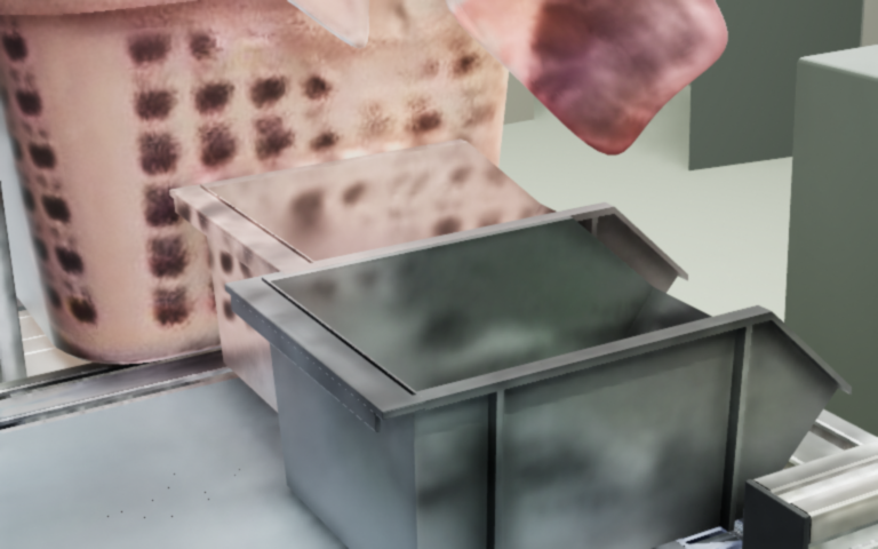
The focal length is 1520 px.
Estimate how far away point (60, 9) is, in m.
0.607
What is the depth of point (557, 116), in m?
0.679
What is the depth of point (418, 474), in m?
0.461
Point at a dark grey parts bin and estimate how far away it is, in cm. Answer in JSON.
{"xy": [391, 411], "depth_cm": 44.1}
